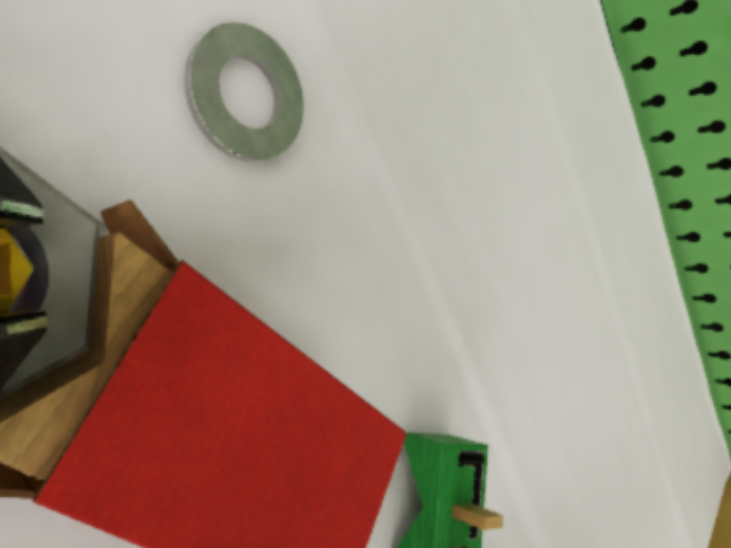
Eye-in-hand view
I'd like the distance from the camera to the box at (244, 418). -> about 21.5 cm
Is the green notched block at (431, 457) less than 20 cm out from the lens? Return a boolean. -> false
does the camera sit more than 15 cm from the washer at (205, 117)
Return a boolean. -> true
